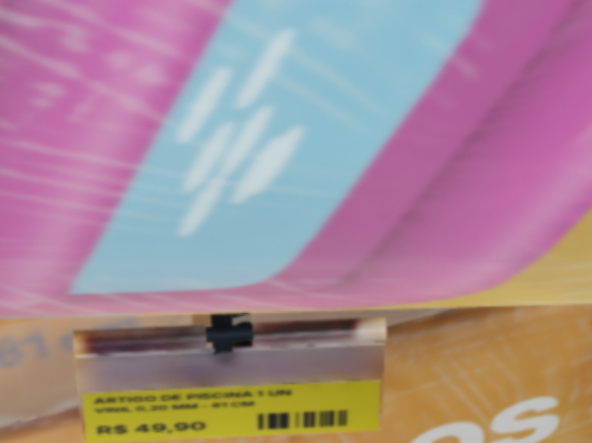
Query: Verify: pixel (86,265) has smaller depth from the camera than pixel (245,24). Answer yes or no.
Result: No
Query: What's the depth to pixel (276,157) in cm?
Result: Approximately 38.3 cm
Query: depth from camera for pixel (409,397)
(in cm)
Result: Approximately 106.0 cm
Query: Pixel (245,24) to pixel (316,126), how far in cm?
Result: Approximately 3.4 cm
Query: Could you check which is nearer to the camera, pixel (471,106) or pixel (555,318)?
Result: Pixel (471,106)
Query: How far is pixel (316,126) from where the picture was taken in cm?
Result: Approximately 37.3 cm
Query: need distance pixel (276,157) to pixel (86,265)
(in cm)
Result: Approximately 4.8 cm
